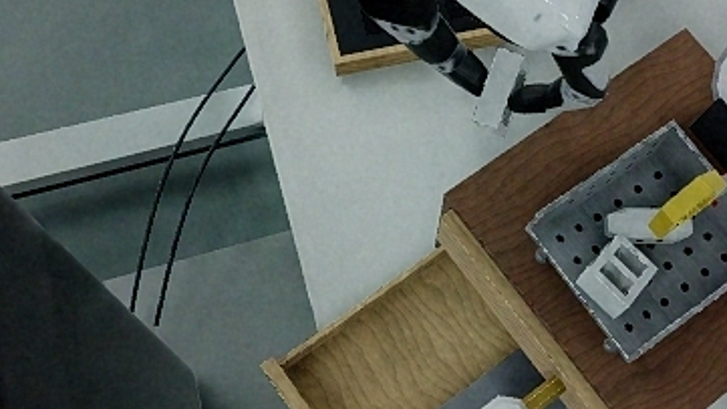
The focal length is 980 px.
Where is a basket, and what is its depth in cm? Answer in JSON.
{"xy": [681, 264], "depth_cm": 43.9}
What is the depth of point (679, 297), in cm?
43.4
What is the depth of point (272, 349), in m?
1.298
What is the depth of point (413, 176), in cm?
54.6
